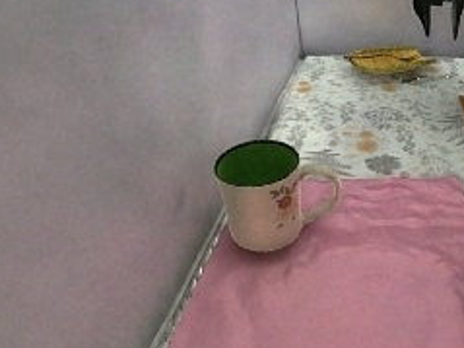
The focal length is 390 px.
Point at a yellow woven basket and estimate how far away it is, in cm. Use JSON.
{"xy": [397, 67], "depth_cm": 84.5}
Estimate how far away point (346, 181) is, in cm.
55.8
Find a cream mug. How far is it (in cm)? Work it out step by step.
Pixel: (274, 166)
Opposite edges: (225, 205), (335, 175)
Size in pixels = sqrt((335 - 225)^2 + (205 - 175)^2) = 114 px
Real size: about 13.7 cm
Distance = focal length * real size / size in pixels = 390 * 13.7 / 114 = 46.9 cm
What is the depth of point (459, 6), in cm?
57.0
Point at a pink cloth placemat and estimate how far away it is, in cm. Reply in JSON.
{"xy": [367, 282], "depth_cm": 40.7}
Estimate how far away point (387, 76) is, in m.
0.90
